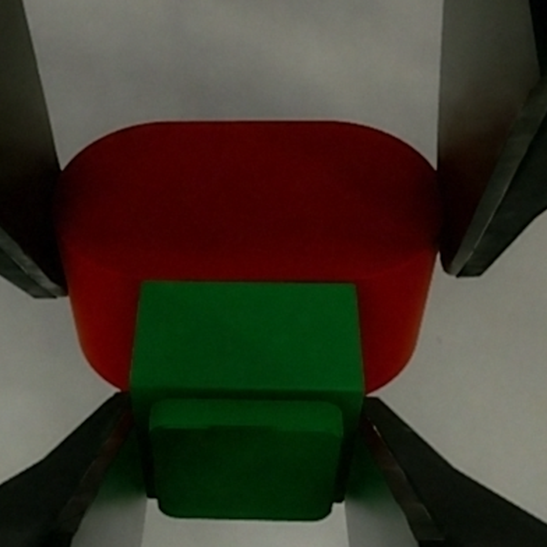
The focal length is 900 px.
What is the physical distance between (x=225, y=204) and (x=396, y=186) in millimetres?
28

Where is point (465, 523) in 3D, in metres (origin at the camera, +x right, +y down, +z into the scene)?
(0.019, 0.025, 0.092)

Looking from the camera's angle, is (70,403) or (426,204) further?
(70,403)

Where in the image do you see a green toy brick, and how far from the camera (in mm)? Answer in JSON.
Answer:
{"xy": [281, 357], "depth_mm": 124}

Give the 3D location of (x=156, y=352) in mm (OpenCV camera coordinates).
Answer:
(-16, 11, 124)

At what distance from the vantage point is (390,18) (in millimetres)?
260

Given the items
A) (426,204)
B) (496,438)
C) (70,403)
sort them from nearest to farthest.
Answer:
(426,204) → (70,403) → (496,438)

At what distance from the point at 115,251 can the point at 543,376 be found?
0.574 feet

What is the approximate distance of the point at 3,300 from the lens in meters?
0.23

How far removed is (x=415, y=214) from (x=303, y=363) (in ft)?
0.11

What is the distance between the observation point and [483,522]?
9.2 centimetres

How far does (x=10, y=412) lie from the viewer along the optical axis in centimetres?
23.2

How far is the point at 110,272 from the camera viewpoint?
0.13 m

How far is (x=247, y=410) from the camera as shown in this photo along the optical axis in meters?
0.12

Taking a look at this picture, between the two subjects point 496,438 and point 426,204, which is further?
point 496,438

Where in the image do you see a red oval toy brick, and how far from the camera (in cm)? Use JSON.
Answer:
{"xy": [297, 190], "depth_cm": 14.8}

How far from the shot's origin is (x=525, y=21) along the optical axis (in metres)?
0.10

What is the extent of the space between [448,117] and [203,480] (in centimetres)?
6.5

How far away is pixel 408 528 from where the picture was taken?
0.09 metres
